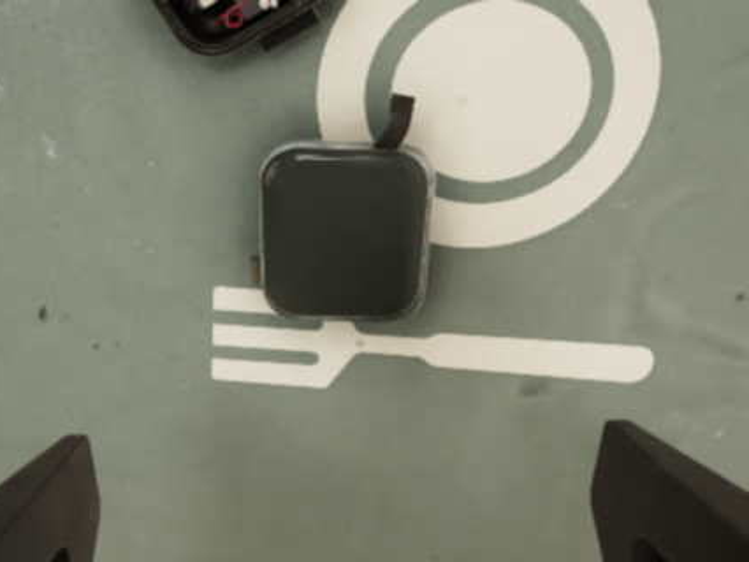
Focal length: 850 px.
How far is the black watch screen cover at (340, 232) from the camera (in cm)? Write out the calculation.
True size ≈ 3.6 cm
Edges: (262, 232), (425, 232)
Size in pixels = 425 - 262 = 163 px
Depth = focal length * true size / size in pixels = 850 * 3.6 / 163 = 18.8 cm
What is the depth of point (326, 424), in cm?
23.1
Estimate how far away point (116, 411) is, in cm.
23.1
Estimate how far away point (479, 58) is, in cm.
17.9
